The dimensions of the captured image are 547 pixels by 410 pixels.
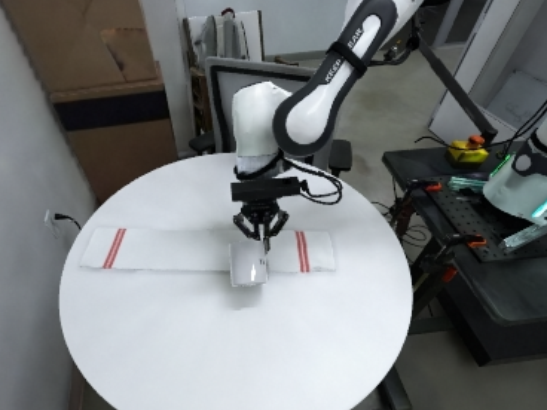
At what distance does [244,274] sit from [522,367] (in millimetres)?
1488

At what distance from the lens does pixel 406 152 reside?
107.1cm

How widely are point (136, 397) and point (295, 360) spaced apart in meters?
0.33

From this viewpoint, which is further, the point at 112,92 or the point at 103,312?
the point at 112,92

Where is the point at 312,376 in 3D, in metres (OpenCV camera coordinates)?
(0.077, 0.350, 0.590)

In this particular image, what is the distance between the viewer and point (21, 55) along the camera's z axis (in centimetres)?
125.7

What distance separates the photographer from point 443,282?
1026 millimetres

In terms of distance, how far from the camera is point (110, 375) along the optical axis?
1.797 feet

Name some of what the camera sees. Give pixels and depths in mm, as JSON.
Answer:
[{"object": "white mug", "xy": [254, 266], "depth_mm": 646}, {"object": "white towel", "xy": [177, 242], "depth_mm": 811}]

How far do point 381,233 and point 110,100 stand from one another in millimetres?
1394

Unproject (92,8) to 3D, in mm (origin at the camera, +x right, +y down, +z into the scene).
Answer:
(-766, -816, 1290)

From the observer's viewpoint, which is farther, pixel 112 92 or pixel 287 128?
pixel 112 92

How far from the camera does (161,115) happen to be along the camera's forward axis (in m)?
1.63

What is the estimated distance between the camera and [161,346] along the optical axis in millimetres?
600

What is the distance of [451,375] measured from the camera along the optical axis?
4.374 ft

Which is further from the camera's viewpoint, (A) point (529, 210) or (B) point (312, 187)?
(B) point (312, 187)

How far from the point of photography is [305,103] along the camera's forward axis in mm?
501

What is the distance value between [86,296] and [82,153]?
1.21 meters
